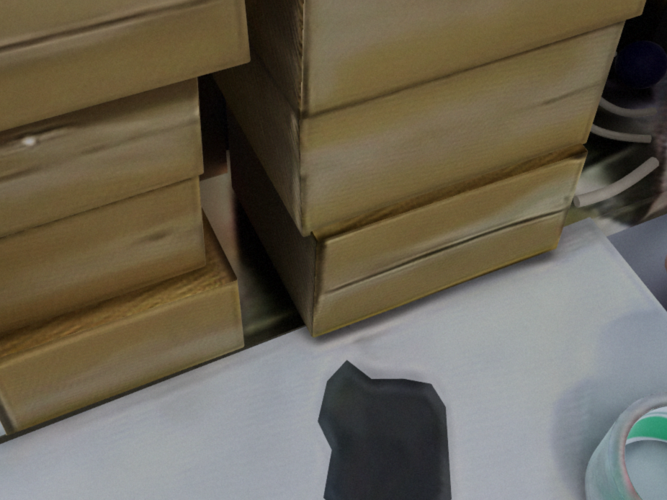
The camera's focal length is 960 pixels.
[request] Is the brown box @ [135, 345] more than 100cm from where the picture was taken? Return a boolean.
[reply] false
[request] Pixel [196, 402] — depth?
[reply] 57.8cm
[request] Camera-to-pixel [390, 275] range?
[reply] 58.8cm
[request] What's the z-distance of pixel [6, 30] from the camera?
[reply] 34.1cm
